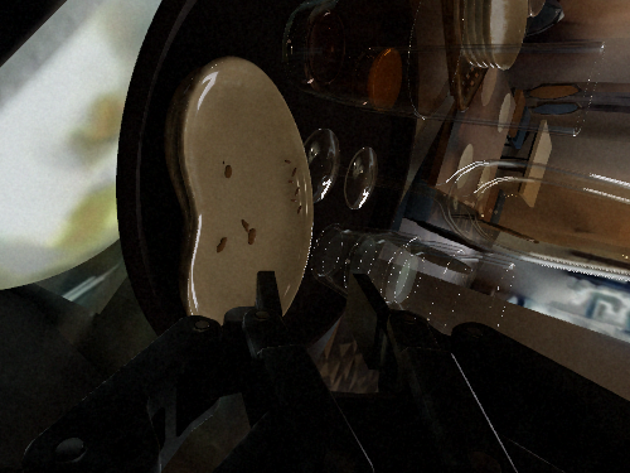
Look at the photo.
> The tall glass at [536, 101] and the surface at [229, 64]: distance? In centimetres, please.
Between the tall glass at [536, 101] and the surface at [229, 64], the distance is 20.5 centimeters.
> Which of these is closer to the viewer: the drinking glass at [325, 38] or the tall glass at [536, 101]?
In the depth comparison of the drinking glass at [325, 38] and the tall glass at [536, 101], the closer one is the drinking glass.
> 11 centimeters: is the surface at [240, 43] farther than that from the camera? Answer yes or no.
yes
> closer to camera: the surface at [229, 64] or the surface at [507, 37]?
Looking at the surface at [229, 64] and the surface at [507, 37], what sits nearer the lens is the surface at [229, 64].
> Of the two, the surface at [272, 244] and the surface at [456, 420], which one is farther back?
Seen from the camera, of the surface at [272, 244] and the surface at [456, 420] the further one is the surface at [272, 244].
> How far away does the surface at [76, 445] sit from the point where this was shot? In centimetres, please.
The surface at [76, 445] is at a depth of 6.8 centimeters.
